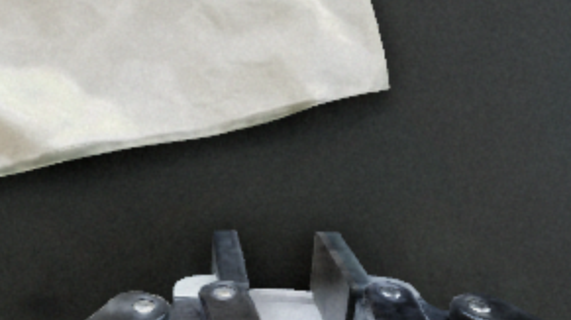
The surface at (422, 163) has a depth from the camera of 192 mm.
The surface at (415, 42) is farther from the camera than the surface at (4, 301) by 42 mm.
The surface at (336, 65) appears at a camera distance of 183 mm.
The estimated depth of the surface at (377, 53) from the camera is 190 mm.
